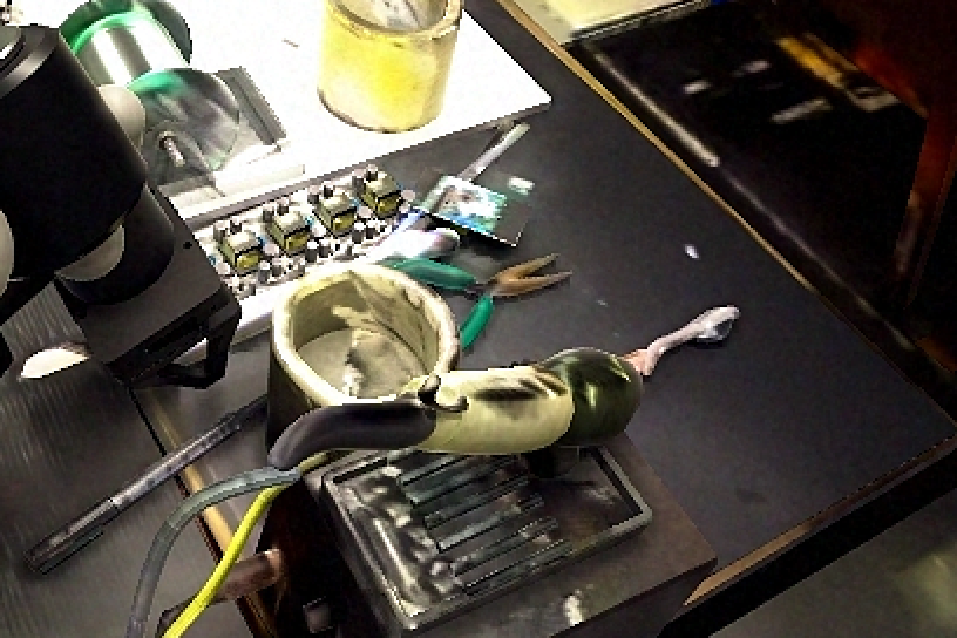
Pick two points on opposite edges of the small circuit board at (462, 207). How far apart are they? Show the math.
Actual span ≈ 7.4 cm
Edge pixels: (412, 189), (522, 229)
Span in pixels = √((522 - 412)² + (229 - 189)²) = 117 px
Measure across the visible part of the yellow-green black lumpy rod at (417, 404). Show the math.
Actual span ≈ 2.3 cm
Edge pixels: (415, 378), (422, 449)
Span in pixels = √((422 - 415)² + (449 - 378)²) = 71 px
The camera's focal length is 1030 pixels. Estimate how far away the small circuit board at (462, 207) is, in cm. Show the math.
Distance from the camera = focal length × actual span / span in pixels = 1030 × 7.4 / 117 = 65.1 cm
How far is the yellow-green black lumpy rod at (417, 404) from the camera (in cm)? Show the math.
Distance from the camera = focal length × actual span / span in pixels = 1030 × 2.3 / 71 = 33.4 cm
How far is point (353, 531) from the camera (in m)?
0.391
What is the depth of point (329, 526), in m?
0.404
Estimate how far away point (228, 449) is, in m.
0.541
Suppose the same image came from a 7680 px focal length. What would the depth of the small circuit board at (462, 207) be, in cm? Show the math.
Distance from the camera = focal length × actual span / span in pixels = 7680 × 7.4 / 117 = 485.7 cm
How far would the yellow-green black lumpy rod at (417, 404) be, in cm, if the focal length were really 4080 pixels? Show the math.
Distance from the camera = focal length × actual span / span in pixels = 4080 × 2.3 / 71 = 132.2 cm
